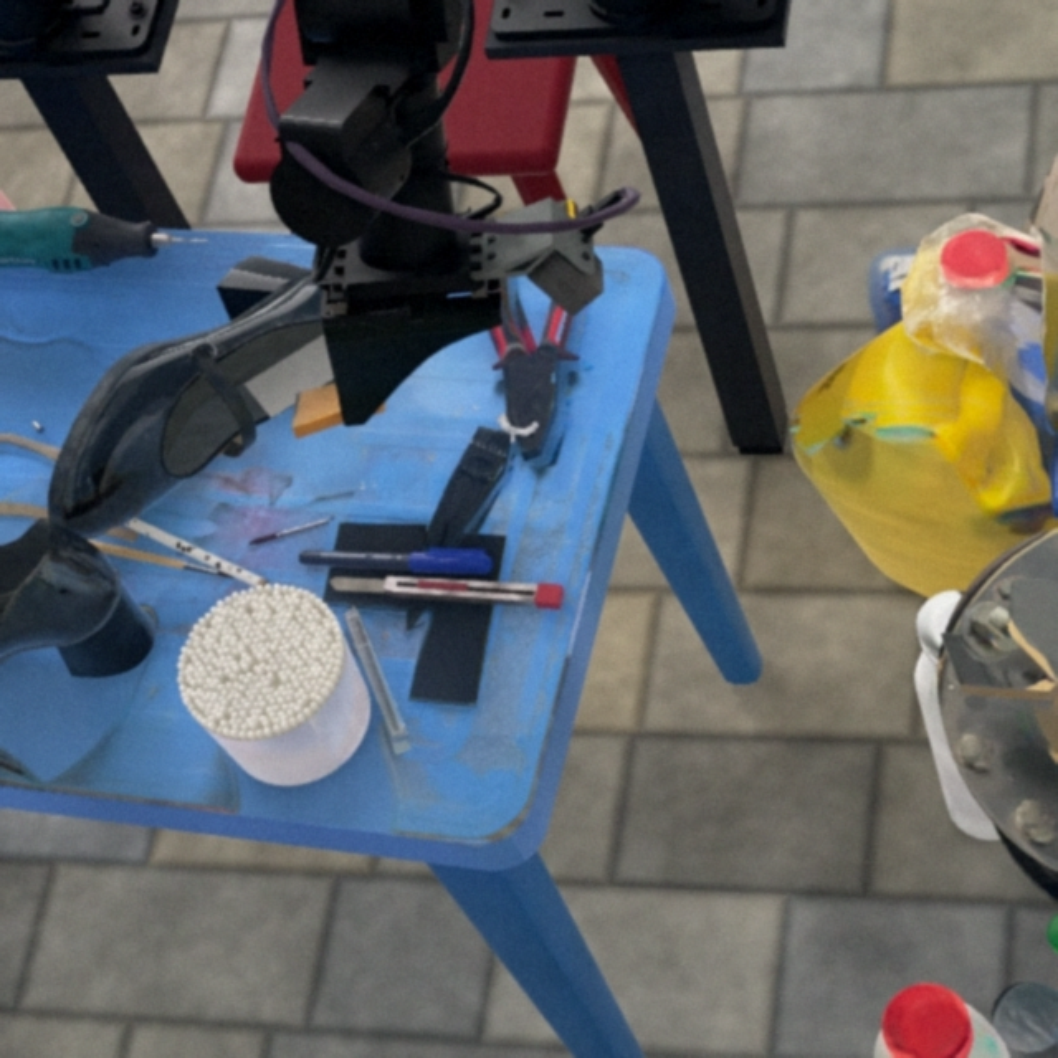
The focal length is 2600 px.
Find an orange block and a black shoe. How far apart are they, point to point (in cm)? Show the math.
Orange block: pixel (321, 400), depth ≈ 152.8 cm
Black shoe: pixel (101, 486), depth ≈ 161.1 cm
Offset in the image plane ≈ 15.1 cm
Depth offset = 161.1 − 152.8 = 8.3 cm
Distance = √(offset in the image plane² + depth offset²) = √(15.1² + 8.3²) = 17.2 cm
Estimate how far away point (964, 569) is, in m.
2.001
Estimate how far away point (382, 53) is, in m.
1.388
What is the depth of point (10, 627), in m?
1.564
